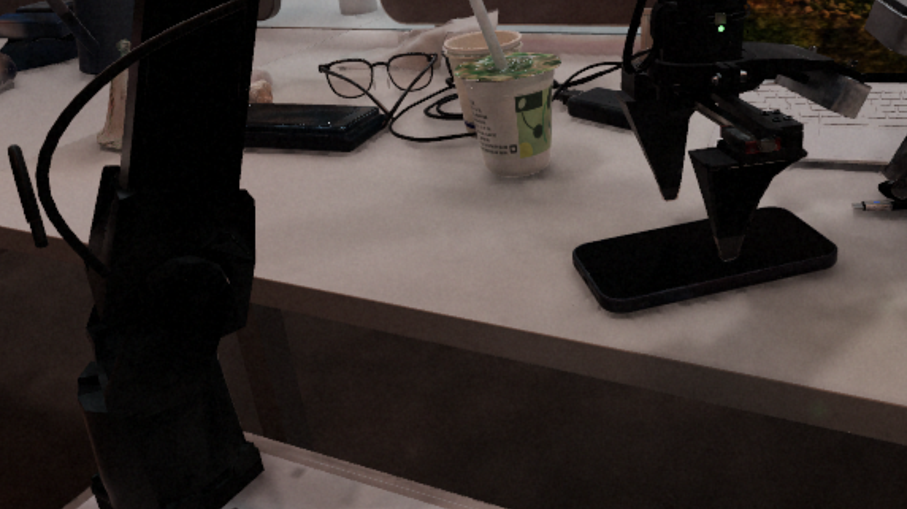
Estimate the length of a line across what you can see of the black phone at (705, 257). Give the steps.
Real size ~ 16.8 cm
Opposite edges: (584, 282), (822, 234)
Apparent size = sqrt((822 - 584)**2 + (282 - 234)**2) = 243 px
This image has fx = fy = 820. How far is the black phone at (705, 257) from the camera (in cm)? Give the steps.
Distance from the camera = focal length * real size / apparent size = 820 * 16.8 / 243 = 56.7 cm
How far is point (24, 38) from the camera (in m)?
1.40
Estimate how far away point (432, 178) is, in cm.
74.1
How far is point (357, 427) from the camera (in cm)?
157.0
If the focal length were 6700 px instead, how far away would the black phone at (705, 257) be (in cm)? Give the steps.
Distance from the camera = focal length * real size / apparent size = 6700 * 16.8 / 243 = 463.2 cm
